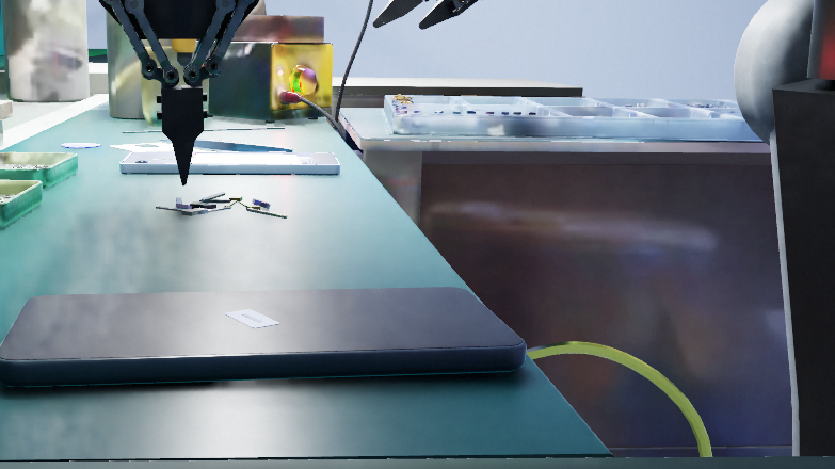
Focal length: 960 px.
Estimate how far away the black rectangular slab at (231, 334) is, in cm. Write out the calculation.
Real span ≈ 16.3 cm
Endpoints: (1, 342), (508, 326)
Span in the image = √((508 - 1)² + (342 - 326)²) = 507 px
Depth = focal length · real span / span in the image = 960 · 16.3 / 507 = 30.9 cm
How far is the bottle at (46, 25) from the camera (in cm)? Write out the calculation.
Real span ≈ 13.0 cm
Endpoints: (2, 27), (86, 24)
Span in the image = √((86 - 2)² + (27 - 24)²) = 84 px
Depth = focal length · real span / span in the image = 960 · 13.0 / 84 = 148.6 cm
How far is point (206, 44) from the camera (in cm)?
55.7
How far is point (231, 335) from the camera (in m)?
0.307
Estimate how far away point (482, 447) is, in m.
0.249
